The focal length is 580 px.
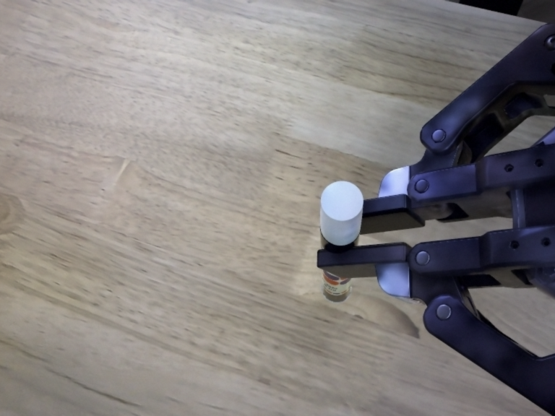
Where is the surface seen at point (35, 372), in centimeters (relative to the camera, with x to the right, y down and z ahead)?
(-15.3, 10.4, 36.4)

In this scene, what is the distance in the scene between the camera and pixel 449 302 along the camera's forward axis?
0.606 feet

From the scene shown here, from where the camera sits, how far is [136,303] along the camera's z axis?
1.219 ft

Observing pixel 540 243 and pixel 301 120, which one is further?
pixel 301 120

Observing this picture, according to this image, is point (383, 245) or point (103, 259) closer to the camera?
point (383, 245)

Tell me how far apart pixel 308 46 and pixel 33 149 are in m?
0.21

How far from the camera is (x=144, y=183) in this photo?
1.308 feet

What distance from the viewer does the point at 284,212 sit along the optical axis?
1.249 ft

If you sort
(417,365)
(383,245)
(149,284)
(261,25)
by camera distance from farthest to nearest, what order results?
(261,25)
(149,284)
(417,365)
(383,245)

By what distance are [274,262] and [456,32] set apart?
21.0cm

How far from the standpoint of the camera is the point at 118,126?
0.42 meters

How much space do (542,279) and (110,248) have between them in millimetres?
284

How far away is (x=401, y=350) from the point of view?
34.4 centimetres

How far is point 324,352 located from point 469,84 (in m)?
0.21

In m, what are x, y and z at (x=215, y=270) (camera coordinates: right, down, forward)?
(-0.040, 0.040, 0.373)

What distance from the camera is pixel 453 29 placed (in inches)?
16.22

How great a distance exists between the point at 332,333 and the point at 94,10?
1.012 ft

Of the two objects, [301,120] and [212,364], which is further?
[301,120]

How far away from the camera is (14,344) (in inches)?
14.63

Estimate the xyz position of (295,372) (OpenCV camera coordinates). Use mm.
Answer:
(11, 99, 347)

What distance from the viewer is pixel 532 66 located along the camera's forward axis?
19.3cm

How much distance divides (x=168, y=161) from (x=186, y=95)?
0.05 m

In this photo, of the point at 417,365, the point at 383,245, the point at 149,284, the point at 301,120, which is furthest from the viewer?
the point at 301,120
